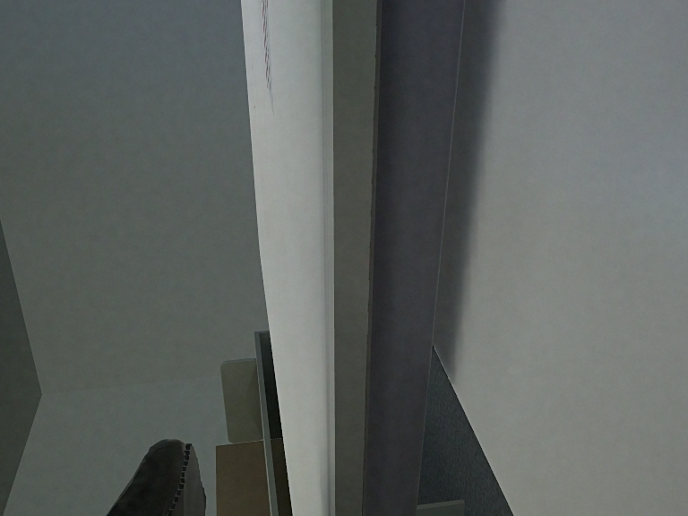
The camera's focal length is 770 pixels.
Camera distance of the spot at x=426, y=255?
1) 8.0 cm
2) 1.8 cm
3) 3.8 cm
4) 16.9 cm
1
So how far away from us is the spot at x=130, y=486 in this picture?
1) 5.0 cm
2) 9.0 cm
2
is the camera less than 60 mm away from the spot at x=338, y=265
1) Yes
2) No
2
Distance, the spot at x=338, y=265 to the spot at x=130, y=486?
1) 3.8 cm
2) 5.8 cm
1
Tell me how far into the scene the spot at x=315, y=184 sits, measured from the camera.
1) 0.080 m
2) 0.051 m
1
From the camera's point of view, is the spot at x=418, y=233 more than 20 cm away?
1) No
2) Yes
1
